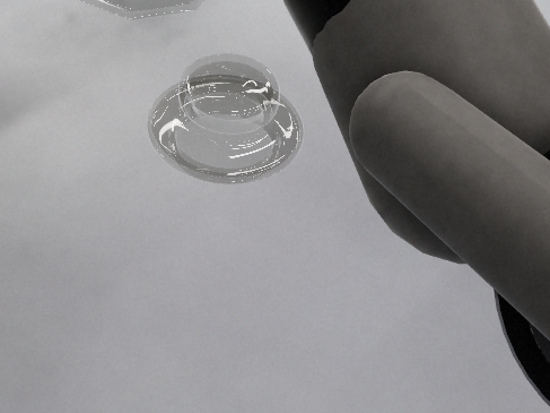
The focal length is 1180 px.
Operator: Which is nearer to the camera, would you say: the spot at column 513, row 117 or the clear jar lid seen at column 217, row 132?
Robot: the spot at column 513, row 117
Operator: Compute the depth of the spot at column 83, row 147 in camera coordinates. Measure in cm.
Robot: 73.4 centimetres
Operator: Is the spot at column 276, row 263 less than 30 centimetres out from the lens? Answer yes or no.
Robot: no
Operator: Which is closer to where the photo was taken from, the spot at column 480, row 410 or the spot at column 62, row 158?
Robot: the spot at column 480, row 410
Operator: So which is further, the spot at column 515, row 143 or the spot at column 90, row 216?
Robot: the spot at column 90, row 216
